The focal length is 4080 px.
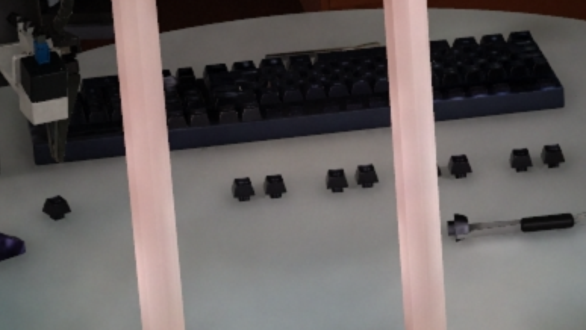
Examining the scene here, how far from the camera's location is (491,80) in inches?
134.03

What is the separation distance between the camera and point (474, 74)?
3393 mm

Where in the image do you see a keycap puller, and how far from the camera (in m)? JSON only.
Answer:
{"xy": [515, 224], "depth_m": 3.151}

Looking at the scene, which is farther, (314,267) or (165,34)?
(165,34)

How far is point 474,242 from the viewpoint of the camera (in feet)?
10.327

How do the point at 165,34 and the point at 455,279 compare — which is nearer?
the point at 455,279

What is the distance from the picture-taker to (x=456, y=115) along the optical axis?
337.4cm

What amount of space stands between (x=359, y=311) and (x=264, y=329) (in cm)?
7.5

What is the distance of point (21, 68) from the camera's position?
10.203 ft

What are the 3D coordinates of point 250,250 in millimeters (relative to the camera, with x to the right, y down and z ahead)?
(-33, 66, 3162)

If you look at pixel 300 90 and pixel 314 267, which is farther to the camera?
pixel 300 90

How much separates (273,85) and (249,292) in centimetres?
34.7

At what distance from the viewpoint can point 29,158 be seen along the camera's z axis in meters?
3.362

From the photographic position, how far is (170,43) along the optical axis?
11.755 ft

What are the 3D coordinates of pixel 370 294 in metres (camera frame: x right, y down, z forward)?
(0.058, 0.097, 3.073)

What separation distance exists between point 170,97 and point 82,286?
0.311 meters

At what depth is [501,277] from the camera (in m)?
3.085

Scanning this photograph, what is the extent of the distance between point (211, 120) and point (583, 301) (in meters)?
0.453
